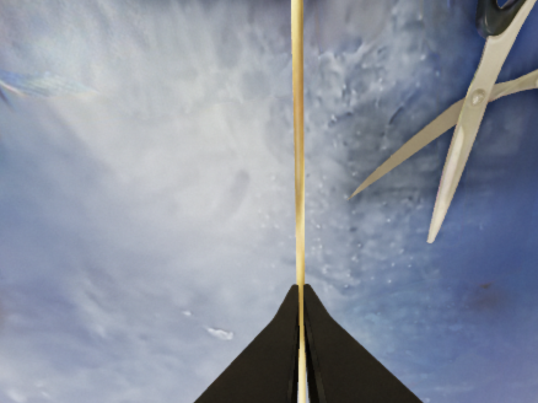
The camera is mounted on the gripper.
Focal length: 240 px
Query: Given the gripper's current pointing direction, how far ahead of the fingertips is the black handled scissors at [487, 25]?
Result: Approximately 123 millimetres.
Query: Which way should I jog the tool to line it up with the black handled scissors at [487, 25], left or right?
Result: Right.
